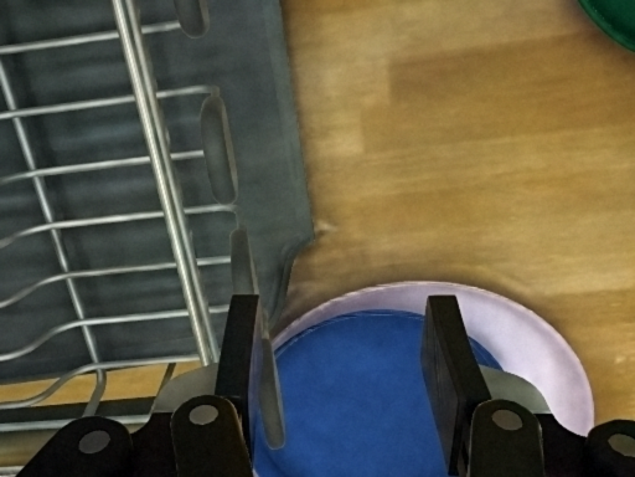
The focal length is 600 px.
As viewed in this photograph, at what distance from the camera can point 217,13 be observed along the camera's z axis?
30.9 centimetres

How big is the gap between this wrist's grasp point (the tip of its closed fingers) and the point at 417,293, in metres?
0.238

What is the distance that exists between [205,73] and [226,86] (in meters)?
0.013

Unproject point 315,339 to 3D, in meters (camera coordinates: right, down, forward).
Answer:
(-0.001, 0.067, 0.401)

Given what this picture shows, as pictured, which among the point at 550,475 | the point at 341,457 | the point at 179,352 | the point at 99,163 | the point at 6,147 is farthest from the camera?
the point at 341,457

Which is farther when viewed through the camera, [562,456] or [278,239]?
[278,239]

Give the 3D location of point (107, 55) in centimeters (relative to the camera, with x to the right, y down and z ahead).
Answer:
(-11.0, -9.5, 31.5)

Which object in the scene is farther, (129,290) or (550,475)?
(129,290)

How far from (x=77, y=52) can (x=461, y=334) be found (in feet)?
0.872

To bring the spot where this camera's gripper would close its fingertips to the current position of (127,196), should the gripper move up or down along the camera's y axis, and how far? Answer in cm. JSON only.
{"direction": "up", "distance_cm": 4.6}

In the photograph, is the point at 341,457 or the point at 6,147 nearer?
the point at 6,147

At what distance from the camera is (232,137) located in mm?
335

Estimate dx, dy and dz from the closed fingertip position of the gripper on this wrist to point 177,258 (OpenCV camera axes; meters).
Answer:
(-0.065, -0.014, 0.097)

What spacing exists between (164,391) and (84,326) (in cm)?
25.2

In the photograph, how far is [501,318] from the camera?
0.394m

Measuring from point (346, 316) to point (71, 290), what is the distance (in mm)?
161

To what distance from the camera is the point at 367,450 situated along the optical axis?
44.0 centimetres

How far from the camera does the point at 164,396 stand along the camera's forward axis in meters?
0.122

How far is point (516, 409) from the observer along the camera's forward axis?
4.40 inches

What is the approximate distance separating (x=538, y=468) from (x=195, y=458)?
2.24 inches

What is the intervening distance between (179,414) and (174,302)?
272 millimetres

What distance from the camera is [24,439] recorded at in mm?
344

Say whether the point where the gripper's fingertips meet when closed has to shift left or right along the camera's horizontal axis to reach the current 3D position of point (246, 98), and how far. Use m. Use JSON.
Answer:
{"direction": "left", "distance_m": 0.045}

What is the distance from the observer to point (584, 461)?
10.8cm

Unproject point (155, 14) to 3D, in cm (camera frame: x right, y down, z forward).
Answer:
(-8.3, -11.4, 30.8)

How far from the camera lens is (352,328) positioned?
1.304ft

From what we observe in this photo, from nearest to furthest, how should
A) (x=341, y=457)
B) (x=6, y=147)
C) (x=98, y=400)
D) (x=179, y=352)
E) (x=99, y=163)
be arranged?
(x=99, y=163), (x=6, y=147), (x=98, y=400), (x=179, y=352), (x=341, y=457)
